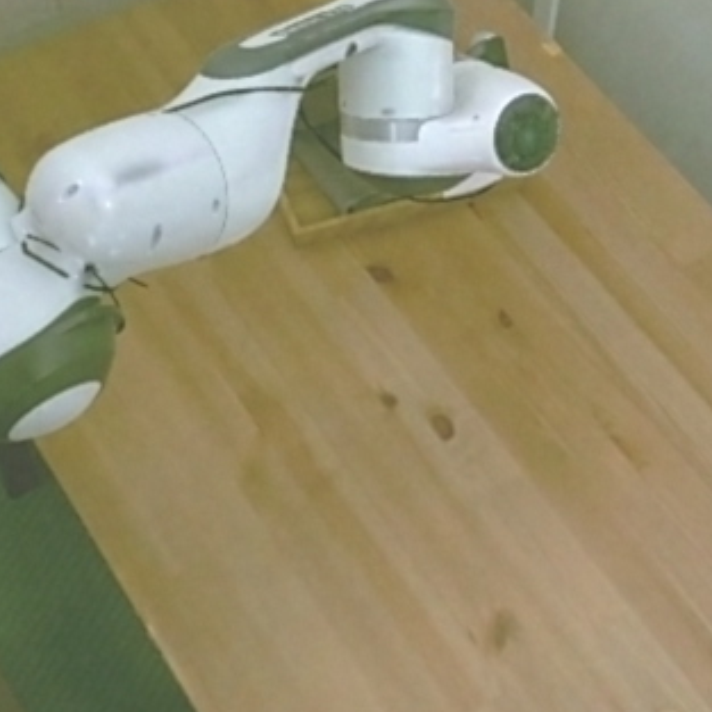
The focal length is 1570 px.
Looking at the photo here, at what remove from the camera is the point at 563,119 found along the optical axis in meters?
1.773

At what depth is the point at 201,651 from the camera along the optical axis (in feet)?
4.660

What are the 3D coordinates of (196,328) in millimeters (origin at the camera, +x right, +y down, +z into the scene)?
(-158, -29, 1611)

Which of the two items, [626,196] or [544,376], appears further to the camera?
[626,196]

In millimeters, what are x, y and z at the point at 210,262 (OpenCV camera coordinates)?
(-149, -98, 1657)

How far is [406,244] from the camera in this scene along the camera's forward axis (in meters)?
1.672

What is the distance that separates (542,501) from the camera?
1.500 meters

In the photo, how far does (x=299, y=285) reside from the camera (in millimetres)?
1641

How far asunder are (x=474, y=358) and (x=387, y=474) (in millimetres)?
159

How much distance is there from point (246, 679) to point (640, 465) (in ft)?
1.386

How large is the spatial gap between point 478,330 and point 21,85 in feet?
1.964

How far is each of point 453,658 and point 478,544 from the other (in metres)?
0.114

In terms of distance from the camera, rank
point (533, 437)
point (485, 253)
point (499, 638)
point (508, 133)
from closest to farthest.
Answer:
point (508, 133) < point (499, 638) < point (533, 437) < point (485, 253)

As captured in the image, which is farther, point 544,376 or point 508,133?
point 544,376

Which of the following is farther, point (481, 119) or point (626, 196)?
point (626, 196)

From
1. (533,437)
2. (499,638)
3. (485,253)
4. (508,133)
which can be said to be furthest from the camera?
(485,253)

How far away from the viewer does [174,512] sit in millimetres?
1496

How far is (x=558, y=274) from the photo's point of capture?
1.650 metres

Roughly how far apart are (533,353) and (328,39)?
19.67 inches

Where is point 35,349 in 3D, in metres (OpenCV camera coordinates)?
(-0.207, -0.006, 1.060)

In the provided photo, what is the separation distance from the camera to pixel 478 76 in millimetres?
1339

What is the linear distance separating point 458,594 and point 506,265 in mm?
381

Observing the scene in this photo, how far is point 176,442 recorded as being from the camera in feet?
5.045
